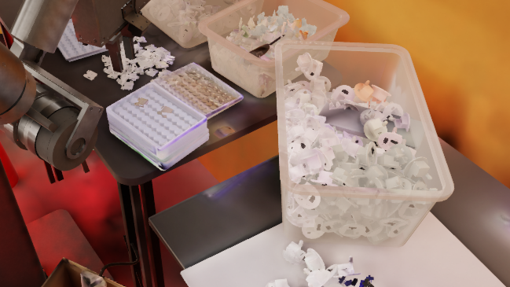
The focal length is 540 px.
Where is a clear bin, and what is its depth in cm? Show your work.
Position in the image: (323, 163)
Edges: (279, 146), (438, 139)
Apparent span = √((438 - 279)² + (146 - 139)²) = 159 px
Real span ≈ 20.0 cm
Depth = focal length · real span / apparent span = 540 · 20.0 / 159 = 67.9 cm
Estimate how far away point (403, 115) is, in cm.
76.5
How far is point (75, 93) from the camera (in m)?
0.67
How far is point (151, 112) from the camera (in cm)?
83.6
